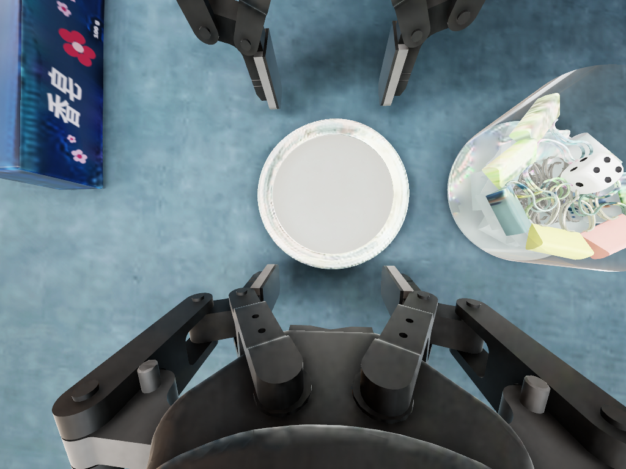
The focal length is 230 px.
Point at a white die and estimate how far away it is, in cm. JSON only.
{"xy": [582, 174], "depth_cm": 11.7}
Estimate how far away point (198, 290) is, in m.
0.18
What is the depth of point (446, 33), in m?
0.17
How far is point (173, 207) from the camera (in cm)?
17.9
